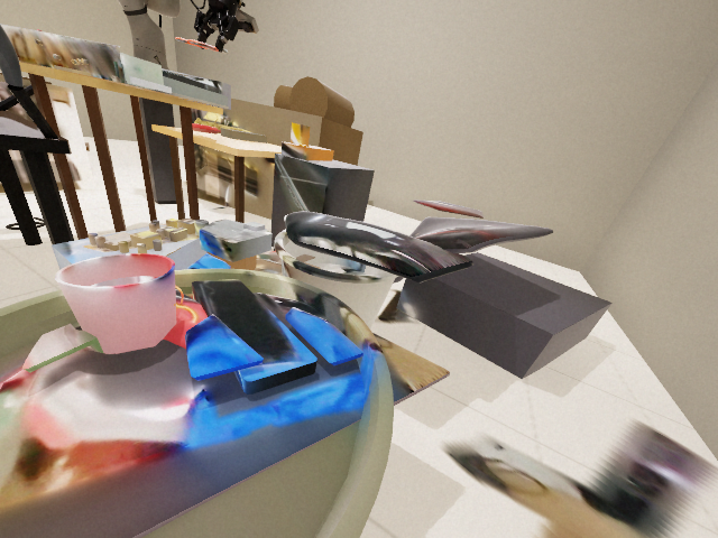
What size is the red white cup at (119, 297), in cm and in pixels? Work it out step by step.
True size ≈ 12.3 cm
Endpoints: (111, 255), (130, 350)
Size in the image = √((130 − 111)² + (350 − 255)²) = 97 px
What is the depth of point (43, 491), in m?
0.186
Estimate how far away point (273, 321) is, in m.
0.367
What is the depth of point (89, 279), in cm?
30.9
